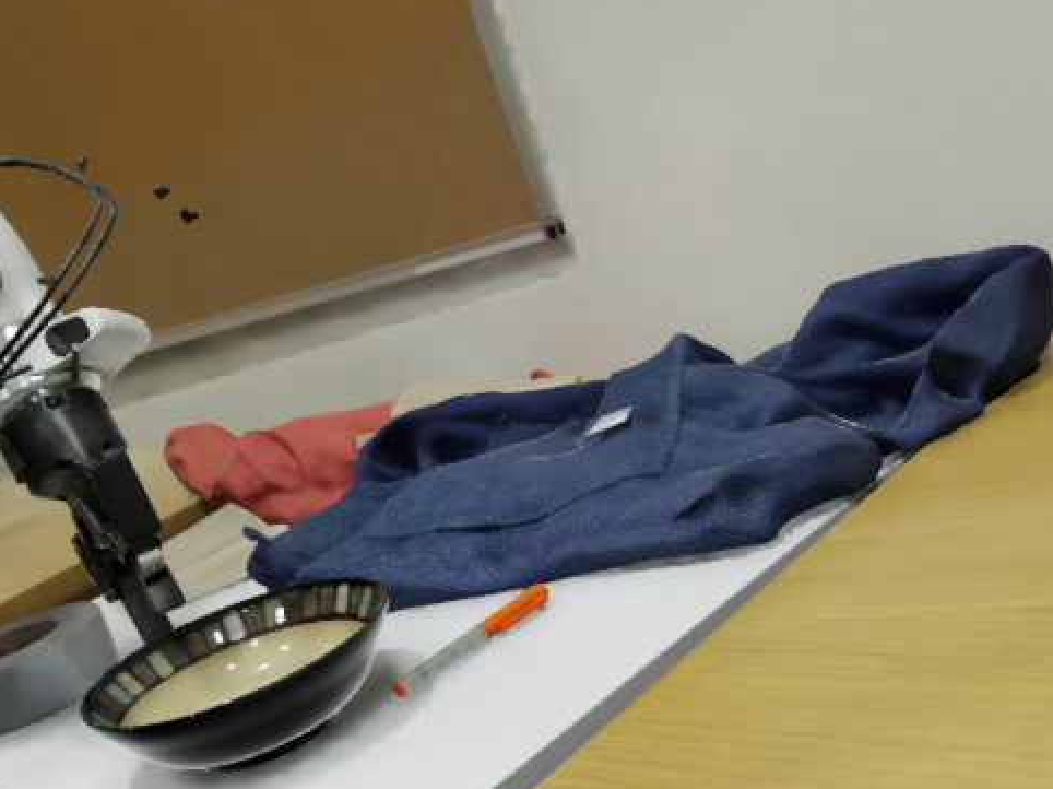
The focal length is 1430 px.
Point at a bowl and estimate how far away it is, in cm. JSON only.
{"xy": [226, 682], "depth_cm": 96.3}
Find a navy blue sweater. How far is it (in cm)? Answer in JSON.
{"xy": [704, 455], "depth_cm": 100.3}
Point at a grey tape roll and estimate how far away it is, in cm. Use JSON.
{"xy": [25, 676], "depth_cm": 107.3}
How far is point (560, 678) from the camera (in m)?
0.835
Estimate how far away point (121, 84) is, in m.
1.874
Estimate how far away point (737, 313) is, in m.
1.421
